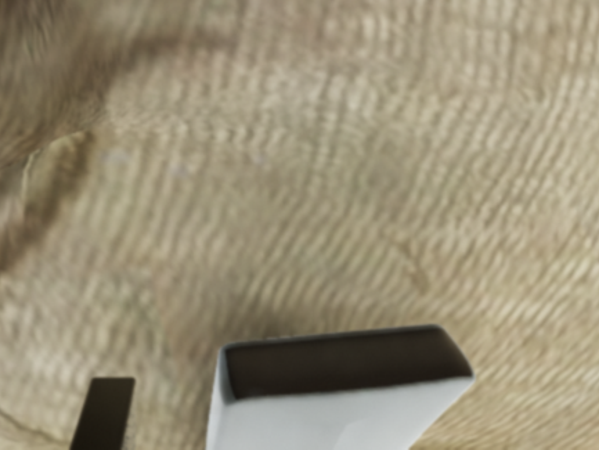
<question>Work out how much the end effector should move sideways and vertically to point at the point at (508, 35). In cm, please. Answer in JSON. Positive means right and down.</question>
<answer>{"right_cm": 2.8, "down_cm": -6.3}</answer>
<question>Please report the left/right offset of the point at (98, 53) from the gripper. In cm, please. Answer in JSON. Use signs: + is right.</question>
<answer>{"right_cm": -5.3}</answer>
<question>Distance from the jaw tips to the point at (508, 35) along the approach axis? In cm, please. Answer in JSON.</question>
<answer>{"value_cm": 3.4}</answer>
<question>The point at (98, 53) — how far ahead of the fingertips along the approach axis? In cm, please. Answer in JSON.</question>
<answer>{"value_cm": 3.6}</answer>
